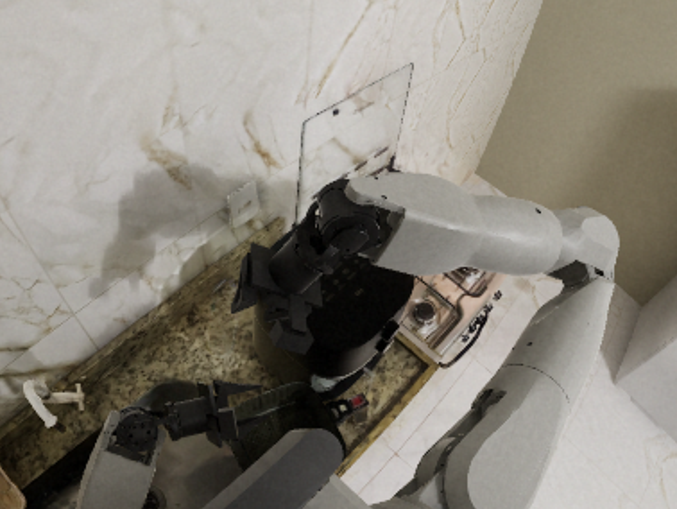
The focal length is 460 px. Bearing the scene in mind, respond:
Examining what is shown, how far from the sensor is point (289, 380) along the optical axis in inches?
36.23

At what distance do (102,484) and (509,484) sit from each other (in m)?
0.533

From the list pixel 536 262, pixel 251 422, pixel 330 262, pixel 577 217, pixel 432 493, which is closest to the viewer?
pixel 432 493

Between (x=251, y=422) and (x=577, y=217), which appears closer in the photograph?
(x=577, y=217)

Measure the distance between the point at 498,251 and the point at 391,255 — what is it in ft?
0.470

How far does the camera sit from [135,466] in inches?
22.20

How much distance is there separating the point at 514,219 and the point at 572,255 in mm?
136

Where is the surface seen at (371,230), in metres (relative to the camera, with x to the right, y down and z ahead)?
(0.035, -0.025, 0.480)

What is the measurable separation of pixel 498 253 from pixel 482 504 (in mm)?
293

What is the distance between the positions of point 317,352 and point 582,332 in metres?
0.423

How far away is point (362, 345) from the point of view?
74.5 cm

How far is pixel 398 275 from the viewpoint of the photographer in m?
0.832

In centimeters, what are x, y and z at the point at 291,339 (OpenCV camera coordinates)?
(-5.2, 9.5, 50.0)

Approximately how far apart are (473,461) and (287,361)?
1.658ft

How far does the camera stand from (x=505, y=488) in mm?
406

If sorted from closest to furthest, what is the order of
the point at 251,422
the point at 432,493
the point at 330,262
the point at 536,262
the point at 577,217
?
the point at 432,493 → the point at 330,262 → the point at 536,262 → the point at 577,217 → the point at 251,422

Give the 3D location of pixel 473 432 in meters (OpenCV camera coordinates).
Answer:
(0.147, 0.181, 0.441)

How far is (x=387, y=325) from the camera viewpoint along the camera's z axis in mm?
784

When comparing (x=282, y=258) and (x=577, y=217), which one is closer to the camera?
(x=282, y=258)

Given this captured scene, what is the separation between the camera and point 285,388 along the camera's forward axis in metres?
0.871

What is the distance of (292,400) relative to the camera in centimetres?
93.2

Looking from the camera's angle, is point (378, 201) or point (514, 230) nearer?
point (378, 201)

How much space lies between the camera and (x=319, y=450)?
0.852 ft
